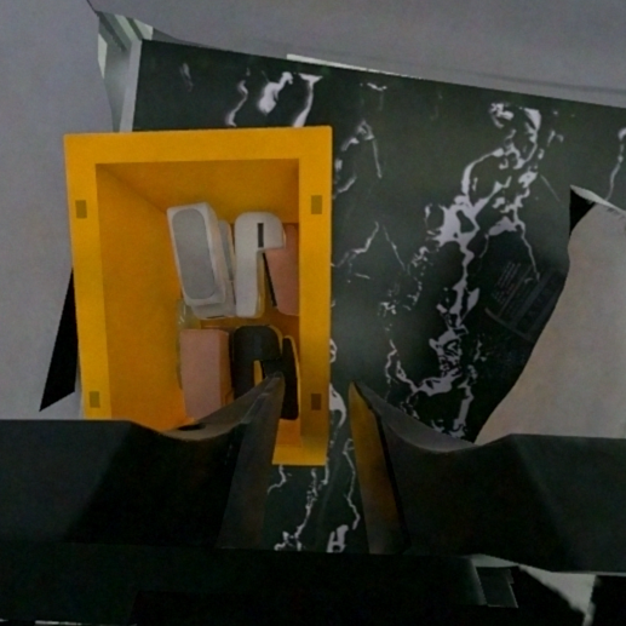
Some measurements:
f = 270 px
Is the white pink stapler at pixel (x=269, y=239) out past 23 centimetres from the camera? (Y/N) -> N
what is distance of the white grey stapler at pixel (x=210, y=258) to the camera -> Around 15.8 centimetres.
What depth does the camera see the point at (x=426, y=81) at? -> 21.2 centimetres.
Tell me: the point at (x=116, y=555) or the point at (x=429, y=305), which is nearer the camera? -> The point at (x=116, y=555), by the look of it.
